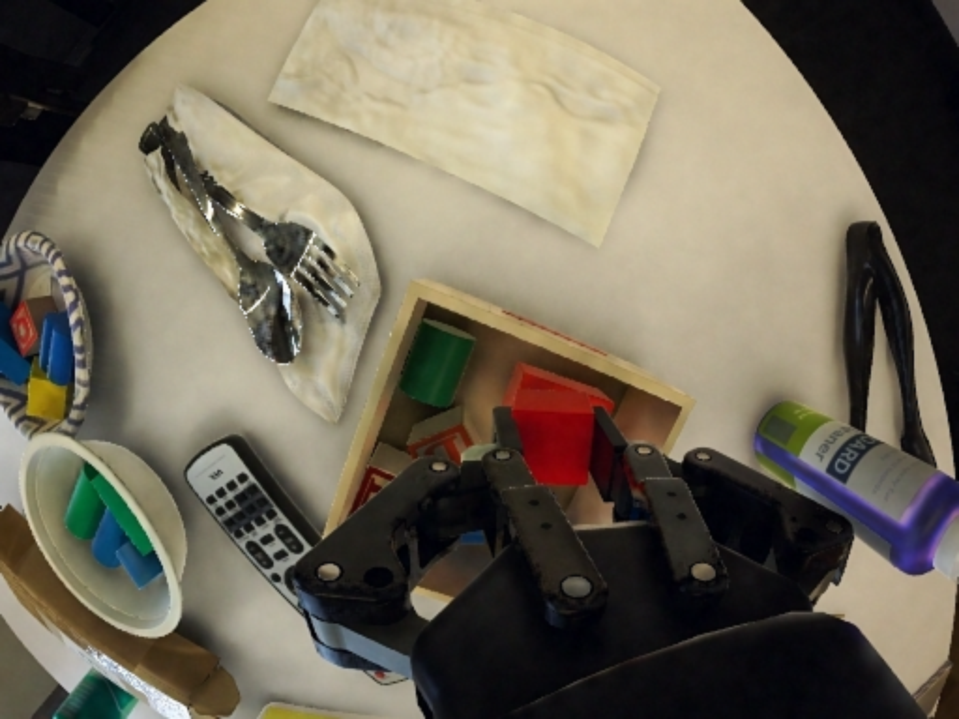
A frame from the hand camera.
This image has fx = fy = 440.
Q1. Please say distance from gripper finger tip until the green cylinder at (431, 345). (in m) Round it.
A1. 0.06

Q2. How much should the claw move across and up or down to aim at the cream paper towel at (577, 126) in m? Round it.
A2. 0.03 to the right, then 0.13 up

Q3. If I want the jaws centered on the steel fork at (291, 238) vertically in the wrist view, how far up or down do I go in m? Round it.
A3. 0.07 up

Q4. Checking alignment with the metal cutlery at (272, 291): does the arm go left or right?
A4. left

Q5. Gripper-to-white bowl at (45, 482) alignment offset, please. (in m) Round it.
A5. 0.34 to the left, then 0.07 down

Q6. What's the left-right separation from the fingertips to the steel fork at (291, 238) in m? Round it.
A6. 0.12 to the left

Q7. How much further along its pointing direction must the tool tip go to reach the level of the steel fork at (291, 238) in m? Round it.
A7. 0.07

